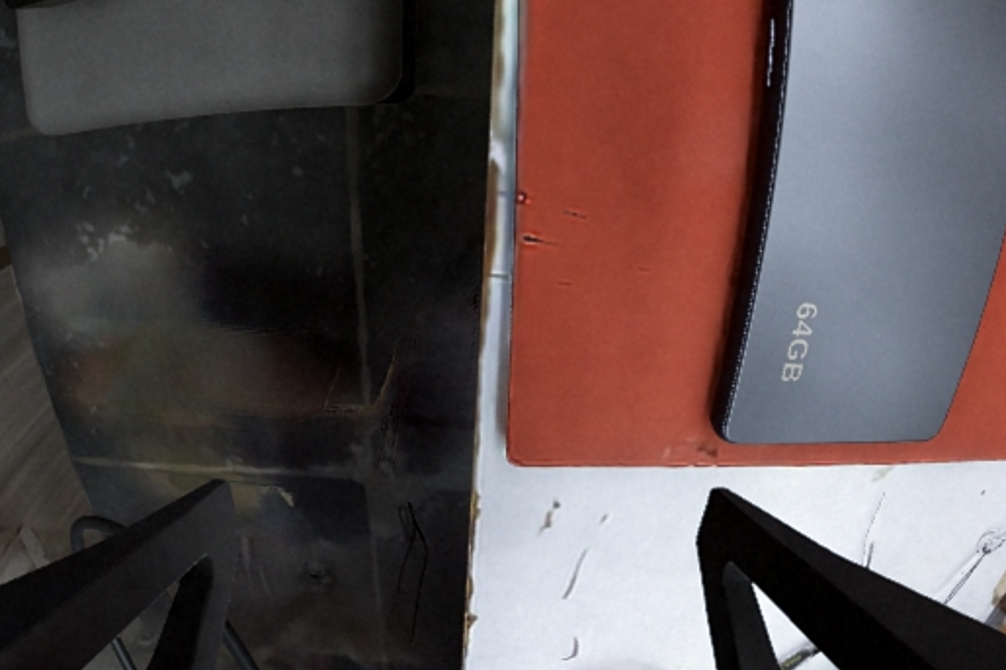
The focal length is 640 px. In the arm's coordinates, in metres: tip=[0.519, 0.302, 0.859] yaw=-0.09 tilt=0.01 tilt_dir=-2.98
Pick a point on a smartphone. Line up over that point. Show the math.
Smartphone: pixel (778, 6)
Spot straight below the gripper: (481, 103)
Gap right in the picture ~ 0.061 m
Gap up in the picture ~ 0.094 m
Picture right, in the arm's axes = (cos(yaw), sin(yaw)) = (cos(-0.09), sin(-0.09)) = (0.996, -0.090)
Picture up, in the arm's axes = (-sin(yaw), cos(yaw)) = (0.090, 0.996)
Move = gap right * picture right + gap up * picture up = 0.061 * (0.996, -0.090) + 0.094 * (0.090, 0.996) = (0.069, 0.088) m
Goal = tip + move = (0.519, 0.302) + (0.069, 0.088) = (0.588, 0.390) m
Distance to move = sqrt(0.069**2 + 0.088**2) = 0.112 m
Lined up before moving (within 0.02 m)? 0.112 >= 0.02, so no
